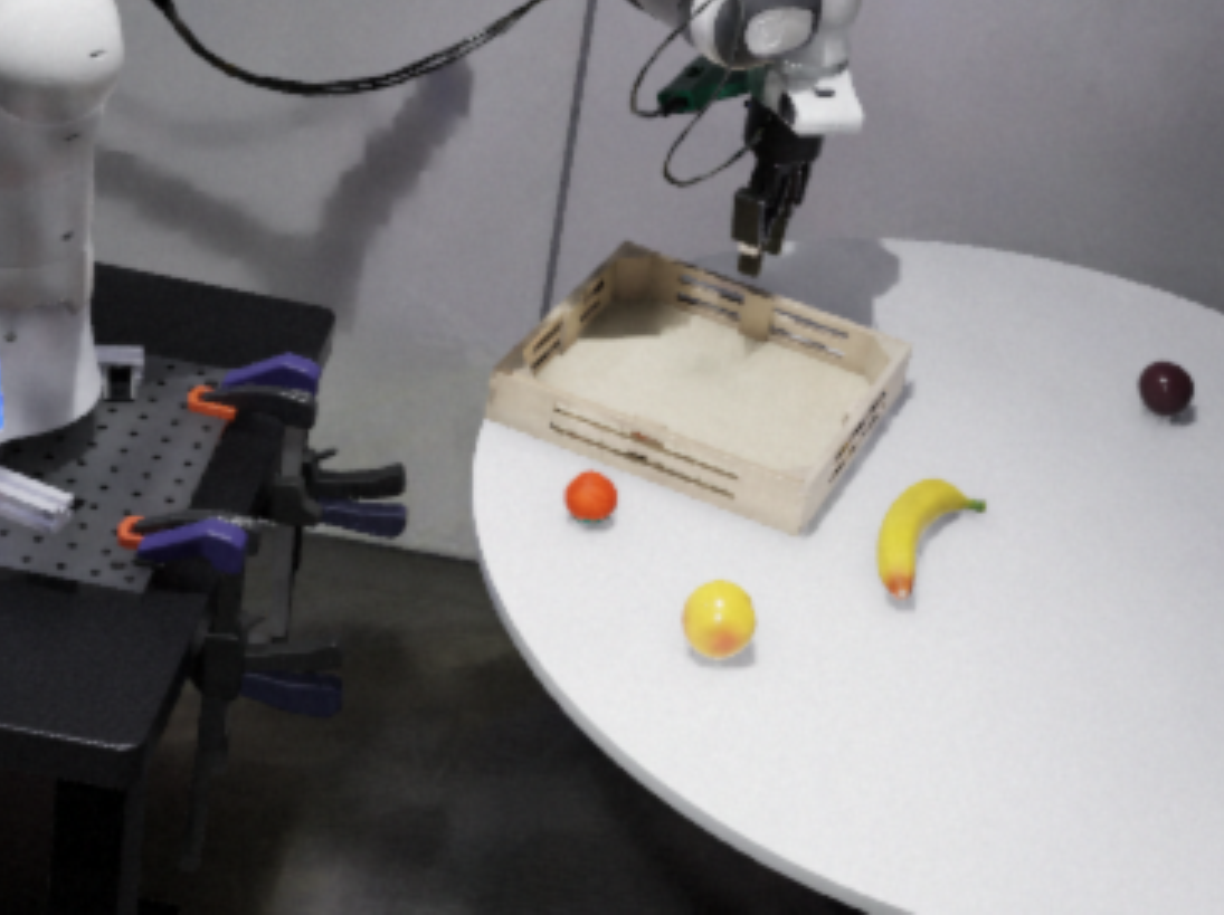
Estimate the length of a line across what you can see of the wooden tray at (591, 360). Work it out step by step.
Physical span ≈ 31.3 cm
Edges: (539, 322), (864, 444)
Span in pixels = √((864 − 539)² + (444 − 322)²) = 347 px
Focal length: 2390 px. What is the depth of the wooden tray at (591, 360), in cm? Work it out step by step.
Depth = focal length × physical span / span in pixels = 2390 × 31.3 / 347 = 215.6 cm
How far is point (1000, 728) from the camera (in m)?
1.865
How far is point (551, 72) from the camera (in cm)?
274.9
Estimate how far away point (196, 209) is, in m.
2.865
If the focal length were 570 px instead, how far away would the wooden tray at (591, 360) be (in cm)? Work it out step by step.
Depth = focal length × physical span / span in pixels = 570 × 31.3 / 347 = 51.4 cm
